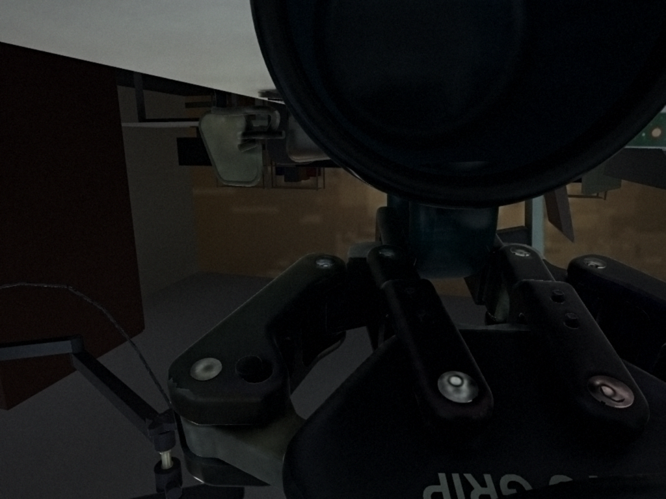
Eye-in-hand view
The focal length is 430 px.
Based on this photo, what's the distance between the point at (55, 210) and the point at (305, 75), in cm?
Answer: 154.5
depth from camera for the point at (305, 75)
[cm]
Answer: 10.5
The point at (623, 462) — depth, in cm?
Answer: 6.6
